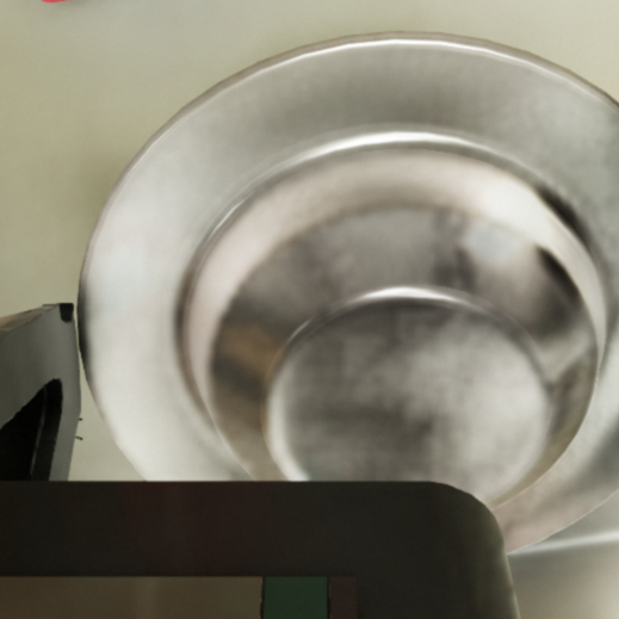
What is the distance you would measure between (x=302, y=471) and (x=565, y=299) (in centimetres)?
3.9

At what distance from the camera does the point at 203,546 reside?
0.074 meters

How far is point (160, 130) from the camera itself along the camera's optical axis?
0.143 meters

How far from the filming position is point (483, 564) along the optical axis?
0.074m

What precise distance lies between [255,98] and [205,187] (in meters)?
0.014

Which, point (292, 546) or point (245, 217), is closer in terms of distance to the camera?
point (292, 546)

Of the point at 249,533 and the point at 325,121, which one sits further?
the point at 325,121

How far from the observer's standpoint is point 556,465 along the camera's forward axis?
172mm

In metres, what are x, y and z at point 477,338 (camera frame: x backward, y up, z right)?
(-0.139, -0.003, 0.020)

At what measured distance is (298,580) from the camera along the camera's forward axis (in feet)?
0.232

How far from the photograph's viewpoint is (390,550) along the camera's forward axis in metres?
0.074

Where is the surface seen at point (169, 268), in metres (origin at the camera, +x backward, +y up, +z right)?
(-0.153, 0.006, -0.018)

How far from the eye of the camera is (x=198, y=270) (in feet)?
0.500

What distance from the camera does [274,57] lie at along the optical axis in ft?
0.453

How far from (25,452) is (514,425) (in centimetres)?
6.1

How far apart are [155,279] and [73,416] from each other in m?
0.022
